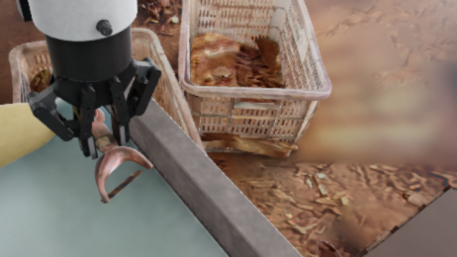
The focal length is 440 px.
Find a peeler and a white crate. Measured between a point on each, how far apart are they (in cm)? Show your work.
Peeler: pixel (106, 160), depth ~ 46.2 cm
White crate: pixel (301, 49), depth ~ 126.4 cm
Offset in the image plane ~ 46.0 cm
Depth offset = 126.4 - 46.2 = 80.2 cm
Straight-line distance = sqrt(offset in the image plane**2 + depth offset**2) = sqrt(46.0**2 + 80.2**2) = 92.5 cm
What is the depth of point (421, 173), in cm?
122.3
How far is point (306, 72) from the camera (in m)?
1.208
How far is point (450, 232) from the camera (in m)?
0.790
